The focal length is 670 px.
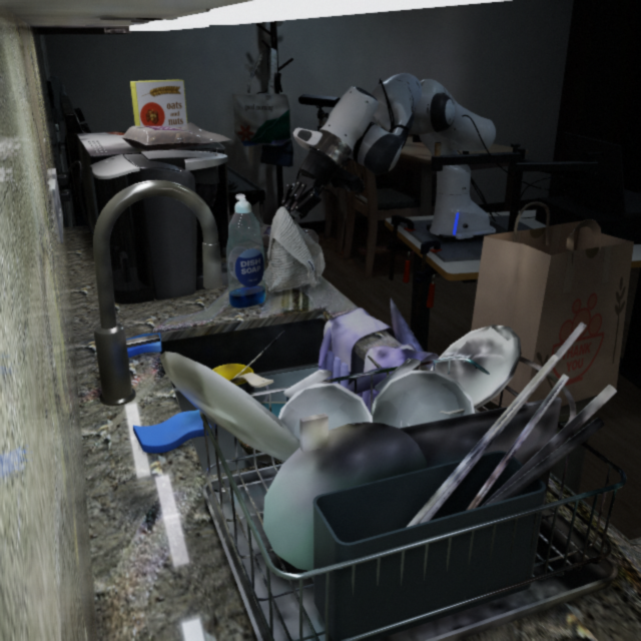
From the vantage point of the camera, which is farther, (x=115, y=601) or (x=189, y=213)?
(x=189, y=213)

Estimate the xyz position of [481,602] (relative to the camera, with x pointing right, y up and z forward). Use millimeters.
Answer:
(159, -279, 661)

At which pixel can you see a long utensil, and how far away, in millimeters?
(577,423), 650 millimeters

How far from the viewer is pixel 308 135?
1.492 m

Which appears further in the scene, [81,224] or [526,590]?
[81,224]

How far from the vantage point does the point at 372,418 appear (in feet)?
2.678

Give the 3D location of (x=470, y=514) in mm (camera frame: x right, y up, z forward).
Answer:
(136, -177, 609)

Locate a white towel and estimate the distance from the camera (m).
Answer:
[295,258], 1.537 m

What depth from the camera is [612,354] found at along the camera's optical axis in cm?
150.3

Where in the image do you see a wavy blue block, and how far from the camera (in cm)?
(174,430), 98.9 cm

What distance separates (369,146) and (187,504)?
98.5 cm

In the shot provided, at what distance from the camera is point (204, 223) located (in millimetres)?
1053

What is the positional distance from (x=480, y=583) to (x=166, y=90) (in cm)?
150.0

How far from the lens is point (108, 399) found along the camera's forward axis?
1.084m

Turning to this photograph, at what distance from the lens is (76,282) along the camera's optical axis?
163.0 cm

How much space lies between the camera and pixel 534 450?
0.760 metres

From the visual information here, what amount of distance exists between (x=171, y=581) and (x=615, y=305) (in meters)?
1.129

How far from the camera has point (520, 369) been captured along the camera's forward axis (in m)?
1.432

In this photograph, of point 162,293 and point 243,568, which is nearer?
point 243,568

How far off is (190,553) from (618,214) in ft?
6.531

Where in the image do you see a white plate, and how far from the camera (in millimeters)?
(278, 439), 678 millimeters
